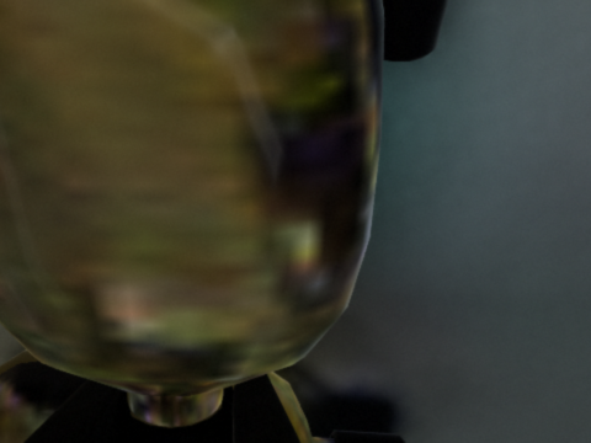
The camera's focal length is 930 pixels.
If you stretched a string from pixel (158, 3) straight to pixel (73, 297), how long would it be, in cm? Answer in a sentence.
Between pixel (158, 3) and pixel (73, 297), the distance is 3.3 centimetres.
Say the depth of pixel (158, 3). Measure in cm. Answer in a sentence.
The camera is separated from pixel (158, 3) by 8.3 centimetres.
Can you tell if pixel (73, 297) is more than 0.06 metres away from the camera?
yes
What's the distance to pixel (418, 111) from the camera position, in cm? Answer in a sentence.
The z-distance from the camera to pixel (418, 111) is 15.1 centimetres.
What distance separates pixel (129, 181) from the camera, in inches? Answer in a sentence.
The camera is separated from pixel (129, 181) by 3.6 inches.
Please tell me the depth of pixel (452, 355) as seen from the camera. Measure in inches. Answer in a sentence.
The estimated depth of pixel (452, 355) from the camera is 7.1 inches.
